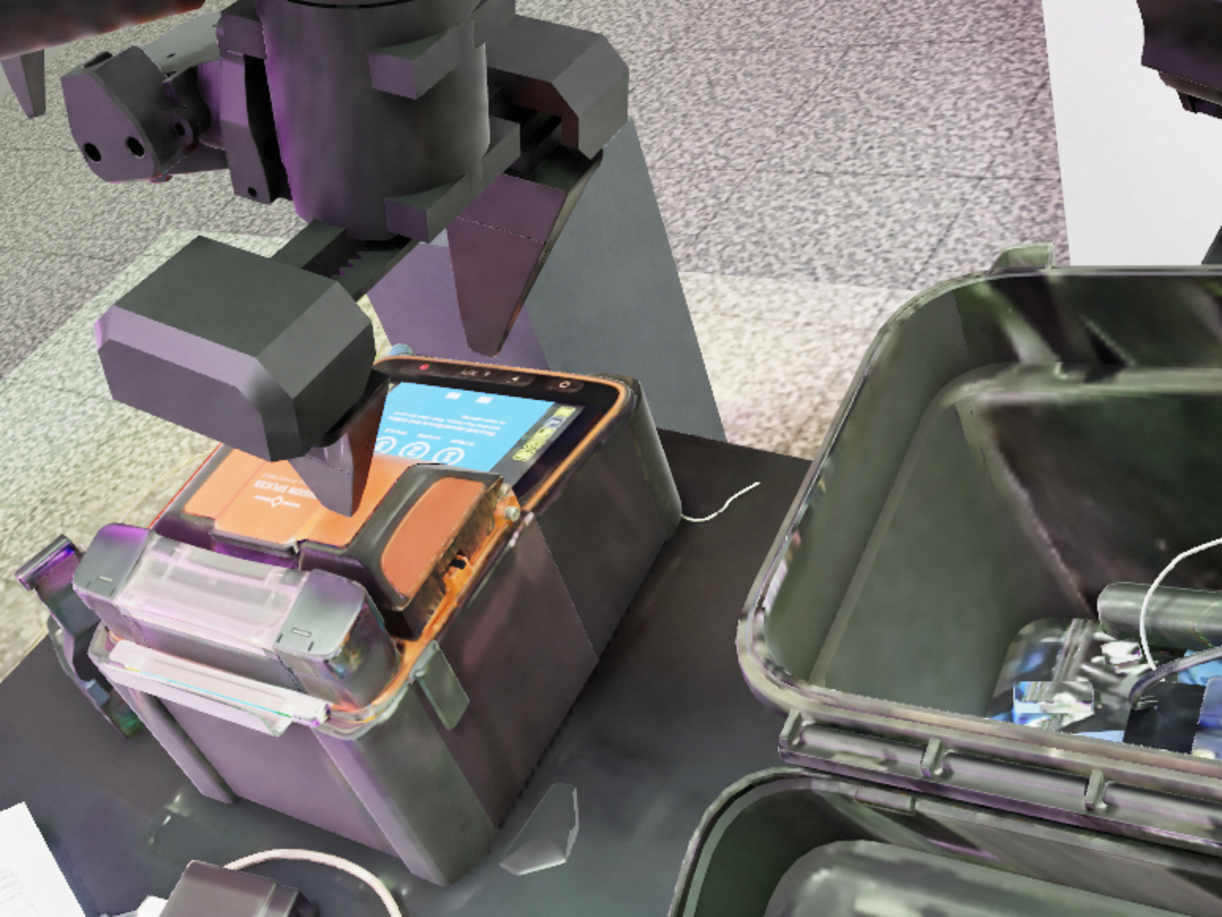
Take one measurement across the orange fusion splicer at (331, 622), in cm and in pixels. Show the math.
Actual size ≈ 20.9 cm
Endpoints: (227, 802), (483, 363)
Apparent size = sqrt((483 - 227)^2 + (802 - 363)^2) = 508 px
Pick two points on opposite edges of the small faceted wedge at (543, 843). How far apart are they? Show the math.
Actual size ≈ 3.5 cm
Endpoints: (523, 874), (576, 796)
Apparent size = sqrt((576 - 523)^2 + (874 - 796)^2) = 94 px
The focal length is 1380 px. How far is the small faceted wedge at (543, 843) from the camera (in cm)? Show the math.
Distance from the camera = focal length * actual size / apparent size = 1380 * 3.5 / 94 = 51.4 cm
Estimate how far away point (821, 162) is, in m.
2.280
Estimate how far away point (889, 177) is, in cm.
217.7
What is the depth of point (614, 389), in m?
0.551
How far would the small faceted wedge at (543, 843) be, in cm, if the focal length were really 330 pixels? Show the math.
Distance from the camera = focal length * actual size / apparent size = 330 * 3.5 / 94 = 12.3 cm
